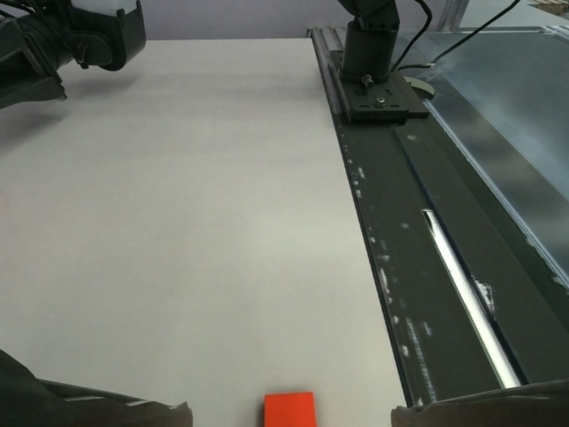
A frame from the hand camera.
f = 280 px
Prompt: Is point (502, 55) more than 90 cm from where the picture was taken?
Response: no

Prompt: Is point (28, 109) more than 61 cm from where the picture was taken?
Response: no

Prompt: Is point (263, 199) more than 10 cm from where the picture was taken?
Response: yes

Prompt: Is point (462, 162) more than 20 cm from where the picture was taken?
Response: yes

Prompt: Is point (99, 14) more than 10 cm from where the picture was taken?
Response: yes

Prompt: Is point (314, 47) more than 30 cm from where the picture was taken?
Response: yes

